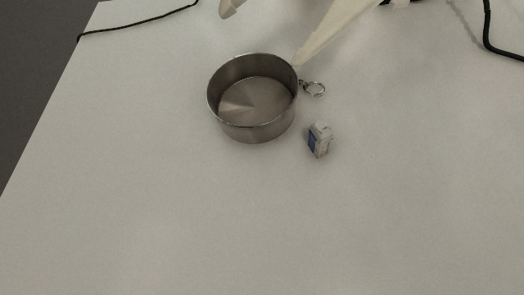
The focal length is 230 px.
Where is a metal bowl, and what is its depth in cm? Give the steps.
Location: (238, 86)
Edge pixels: (227, 60), (290, 125)
Size in the image = √((290 − 227)² + (125 − 60)²) = 91 px
Actual size ≈ 8.3 cm
Depth = focal length × actual size / size in the image = 230 × 8.3 / 91 = 21.0 cm
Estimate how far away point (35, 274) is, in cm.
17.8
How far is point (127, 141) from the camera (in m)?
0.22
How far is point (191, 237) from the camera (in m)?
0.18
